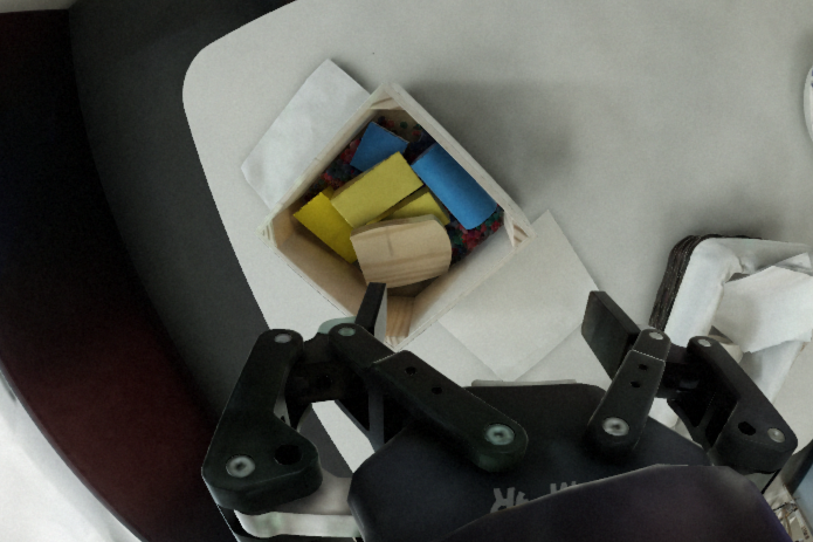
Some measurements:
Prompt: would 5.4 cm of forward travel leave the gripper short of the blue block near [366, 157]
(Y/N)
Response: Y

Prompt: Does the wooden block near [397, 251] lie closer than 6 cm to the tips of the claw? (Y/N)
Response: N

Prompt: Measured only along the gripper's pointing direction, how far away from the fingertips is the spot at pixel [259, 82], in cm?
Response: 14.2 cm

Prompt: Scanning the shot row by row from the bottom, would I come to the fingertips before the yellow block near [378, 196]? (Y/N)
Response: Y

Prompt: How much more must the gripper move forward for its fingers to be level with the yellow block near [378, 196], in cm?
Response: 10.7 cm

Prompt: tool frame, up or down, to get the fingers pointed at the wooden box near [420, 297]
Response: down

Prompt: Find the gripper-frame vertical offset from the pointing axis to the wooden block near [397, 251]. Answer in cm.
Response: 1.6 cm down

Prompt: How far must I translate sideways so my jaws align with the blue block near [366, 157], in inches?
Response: 2.7 in to the left

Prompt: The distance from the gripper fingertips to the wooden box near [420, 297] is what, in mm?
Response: 144 mm

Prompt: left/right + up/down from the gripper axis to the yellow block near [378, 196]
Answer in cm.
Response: 5.9 cm to the left; 2.5 cm up

